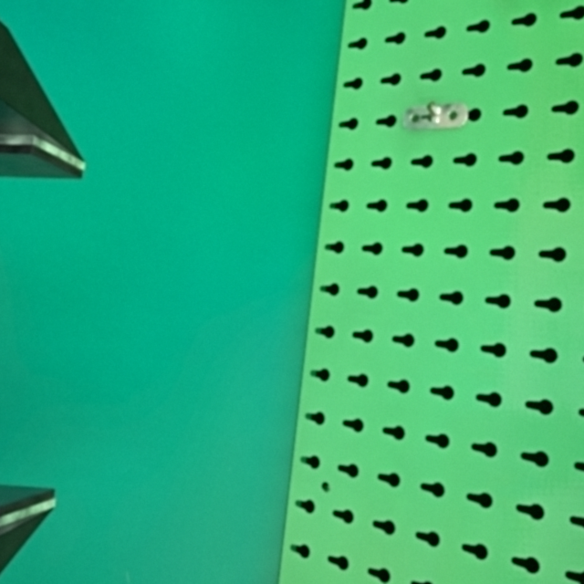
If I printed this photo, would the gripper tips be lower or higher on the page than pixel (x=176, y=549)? Higher.
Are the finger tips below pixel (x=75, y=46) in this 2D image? Yes.
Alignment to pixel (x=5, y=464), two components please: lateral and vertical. 17.0 cm left / 8.6 cm down.
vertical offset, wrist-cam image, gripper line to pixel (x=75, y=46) 20.7 cm up.
